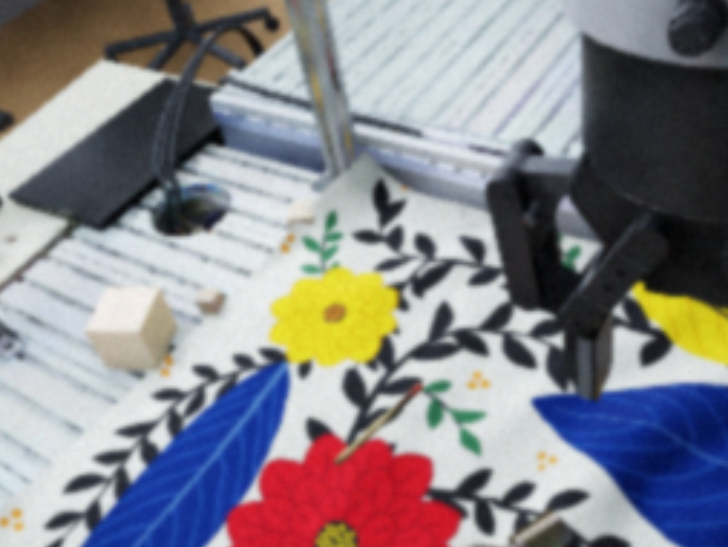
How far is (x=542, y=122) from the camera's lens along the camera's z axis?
0.89 meters

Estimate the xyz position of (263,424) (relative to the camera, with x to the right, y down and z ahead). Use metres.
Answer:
(-0.091, 0.136, 0.745)

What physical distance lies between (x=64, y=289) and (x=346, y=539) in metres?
0.47

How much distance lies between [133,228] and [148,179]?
0.07 metres

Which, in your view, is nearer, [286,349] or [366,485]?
[366,485]

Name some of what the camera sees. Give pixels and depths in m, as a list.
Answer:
- large wooden cube [133,329]: 0.778 m

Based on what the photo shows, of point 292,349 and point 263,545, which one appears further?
point 292,349

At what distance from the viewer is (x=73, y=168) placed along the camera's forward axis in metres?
1.07

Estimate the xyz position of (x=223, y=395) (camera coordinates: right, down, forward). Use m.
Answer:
(-0.133, 0.115, 0.778)

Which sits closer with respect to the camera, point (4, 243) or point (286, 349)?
point (286, 349)

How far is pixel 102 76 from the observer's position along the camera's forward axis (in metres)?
1.29

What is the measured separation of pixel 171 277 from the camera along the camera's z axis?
928 mm

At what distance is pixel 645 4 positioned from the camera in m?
0.17

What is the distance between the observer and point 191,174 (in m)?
1.07

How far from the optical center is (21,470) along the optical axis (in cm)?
75.5

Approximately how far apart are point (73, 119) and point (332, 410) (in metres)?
0.70

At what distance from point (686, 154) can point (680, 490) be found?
49.8 cm

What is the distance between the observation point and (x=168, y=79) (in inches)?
47.46
